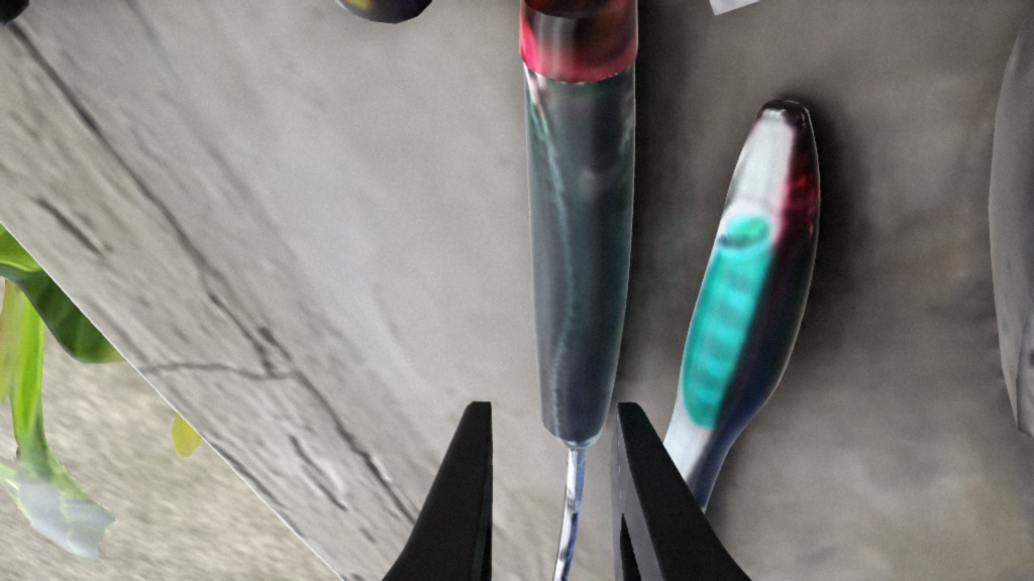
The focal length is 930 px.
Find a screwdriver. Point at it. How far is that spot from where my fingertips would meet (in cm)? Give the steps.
Where the fingertips would meet: at (552, 427), depth: about 13.5 cm
Screwdriver: at (585, 144), depth: about 10.1 cm
Ahead = object depth - fingertip depth = 10.1 - 13.5 = -3.4 cm
Right of the fingertips: about 0.2 cm
Down from the fingertips: about -3.6 cm
Total distance = sqrt(ahead^2 + right^2 + down^2) = sqrt((-3.4)^2 + 0.2^2 + (-3.6)^2) = 5.0 cm
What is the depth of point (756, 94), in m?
0.104
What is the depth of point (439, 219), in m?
0.132
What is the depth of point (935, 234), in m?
0.111
